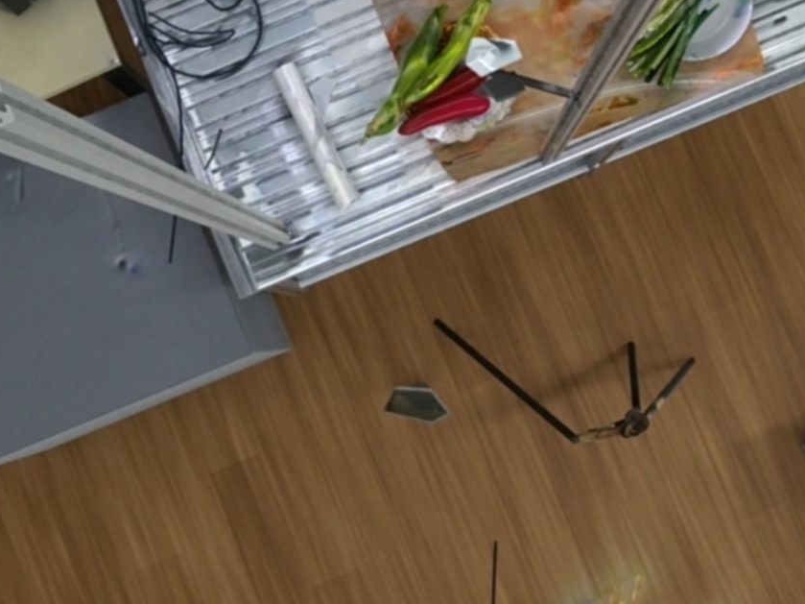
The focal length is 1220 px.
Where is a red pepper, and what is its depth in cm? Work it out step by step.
Position in the image: (437, 117)
Opposite edges: (401, 124), (489, 99)
Span in the image = sqrt((489 - 401)**2 + (124 - 99)**2) = 91 px
Real span ~ 15.5 cm
Depth = focal length * real span / span in the image = 1220 * 15.5 / 91 = 207.8 cm
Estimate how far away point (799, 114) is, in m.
2.879
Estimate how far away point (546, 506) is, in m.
2.803
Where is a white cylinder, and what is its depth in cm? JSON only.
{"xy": [315, 136], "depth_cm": 206.8}
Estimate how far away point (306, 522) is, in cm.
279.6
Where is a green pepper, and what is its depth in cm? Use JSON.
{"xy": [458, 43], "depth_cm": 205.0}
